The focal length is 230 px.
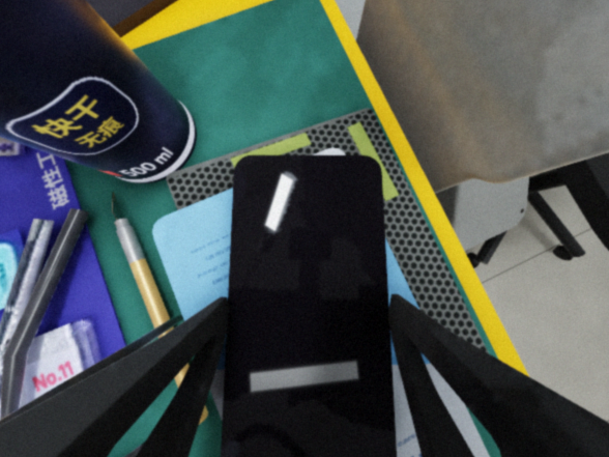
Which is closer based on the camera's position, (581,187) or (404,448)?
(404,448)

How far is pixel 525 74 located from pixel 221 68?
17.6 centimetres

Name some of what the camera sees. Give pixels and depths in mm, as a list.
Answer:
- phone screen (327,254): 112 mm
- green work mat (300,82): 156 mm

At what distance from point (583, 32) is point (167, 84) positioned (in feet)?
0.703

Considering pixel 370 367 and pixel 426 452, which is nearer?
pixel 426 452

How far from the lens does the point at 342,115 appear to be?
0.154 meters

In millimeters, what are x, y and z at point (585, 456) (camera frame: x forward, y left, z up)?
(37, -44, -35)

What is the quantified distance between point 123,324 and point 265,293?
0.100m

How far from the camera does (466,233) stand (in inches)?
19.75

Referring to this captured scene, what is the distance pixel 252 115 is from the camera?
0.155 metres

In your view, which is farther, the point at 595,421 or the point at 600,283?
the point at 600,283

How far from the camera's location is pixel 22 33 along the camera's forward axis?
64 millimetres

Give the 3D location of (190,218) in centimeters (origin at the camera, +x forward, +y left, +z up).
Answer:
(12.0, 5.6, 0.7)

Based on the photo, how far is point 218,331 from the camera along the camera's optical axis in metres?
0.102

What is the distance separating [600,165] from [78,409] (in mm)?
730

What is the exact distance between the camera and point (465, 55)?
0.351 ft

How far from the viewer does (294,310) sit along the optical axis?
11.2 centimetres

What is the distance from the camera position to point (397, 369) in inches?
4.46
